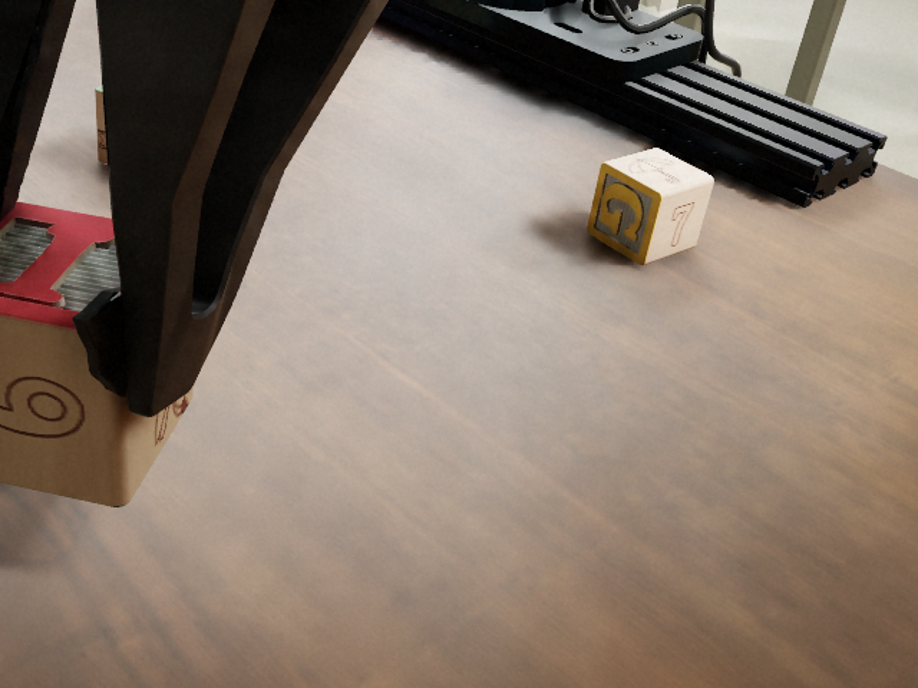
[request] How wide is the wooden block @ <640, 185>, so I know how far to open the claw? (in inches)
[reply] That'd be about 1.6 inches.
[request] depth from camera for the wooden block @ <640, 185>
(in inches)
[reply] Maybe 16.5 inches.
